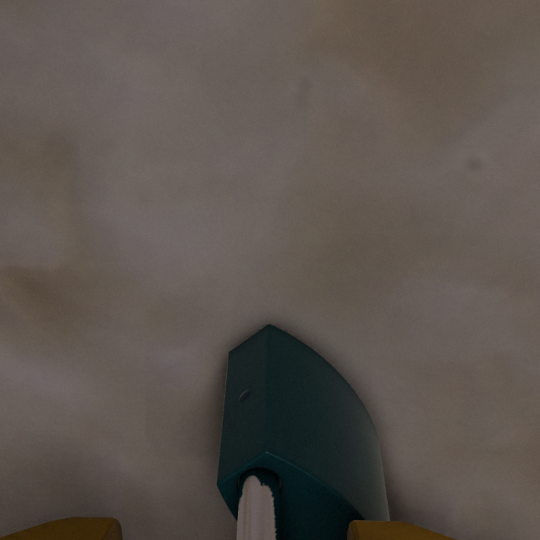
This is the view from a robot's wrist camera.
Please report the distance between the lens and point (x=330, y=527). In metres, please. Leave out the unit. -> 0.102
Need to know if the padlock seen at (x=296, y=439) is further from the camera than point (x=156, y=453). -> No.
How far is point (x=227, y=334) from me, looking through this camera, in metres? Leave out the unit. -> 0.122
